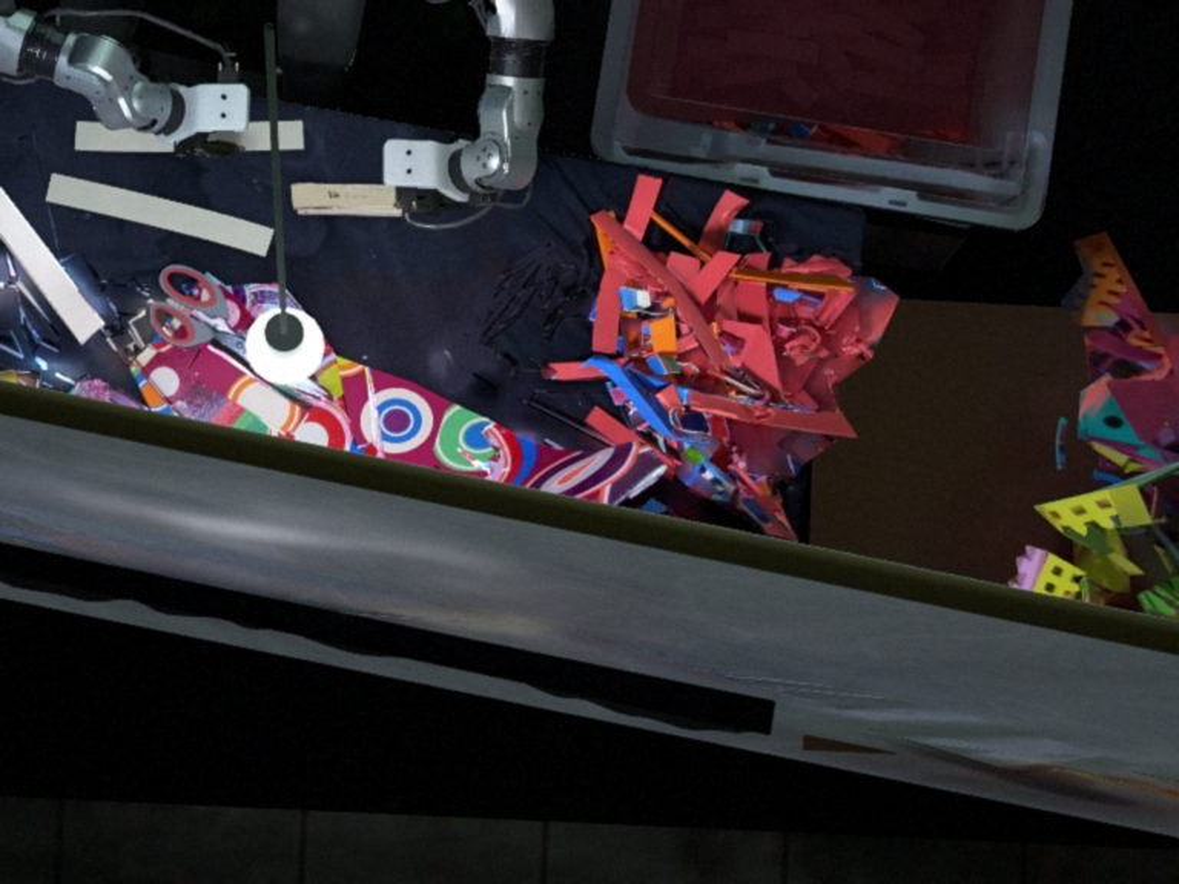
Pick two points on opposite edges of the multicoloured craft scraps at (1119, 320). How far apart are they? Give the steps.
True span: about 28.1 cm
Edges: (1109, 238), (1138, 470)
Apparent span = sqrt((1138 - 1109)^2 + (470 - 238)^2) = 234 px
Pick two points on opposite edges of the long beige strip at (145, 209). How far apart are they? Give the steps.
True span: about 24.6 cm
Edges: (49, 185), (269, 241)
Apparent span = sqrt((269 - 49)^2 + (241 - 185)^2) = 227 px
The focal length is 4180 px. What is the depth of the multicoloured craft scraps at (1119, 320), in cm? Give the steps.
Distance = focal length * true span / apparent span = 4180 * 28.1 / 234 = 502.0 cm
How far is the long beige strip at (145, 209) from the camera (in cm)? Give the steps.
Distance = focal length * true span / apparent span = 4180 * 24.6 / 227 = 453.0 cm
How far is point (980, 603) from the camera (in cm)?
340.8
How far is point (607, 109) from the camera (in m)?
4.823
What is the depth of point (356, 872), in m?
5.175
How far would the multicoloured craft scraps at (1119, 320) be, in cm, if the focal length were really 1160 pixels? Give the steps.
Distance = focal length * true span / apparent span = 1160 * 28.1 / 234 = 139.3 cm
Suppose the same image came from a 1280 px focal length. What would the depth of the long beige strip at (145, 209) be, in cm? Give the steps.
Distance = focal length * true span / apparent span = 1280 * 24.6 / 227 = 138.7 cm
